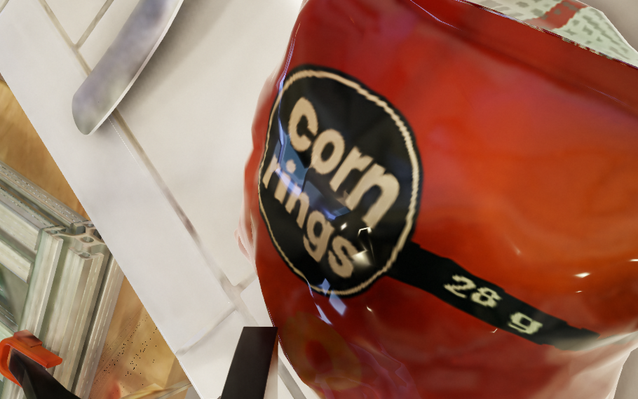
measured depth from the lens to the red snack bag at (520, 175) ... 12.7 cm
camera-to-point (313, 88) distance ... 15.3 cm
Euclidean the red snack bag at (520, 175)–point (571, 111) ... 1.5 cm
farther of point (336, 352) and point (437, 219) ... point (336, 352)
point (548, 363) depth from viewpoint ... 13.4 cm
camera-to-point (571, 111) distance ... 12.9 cm
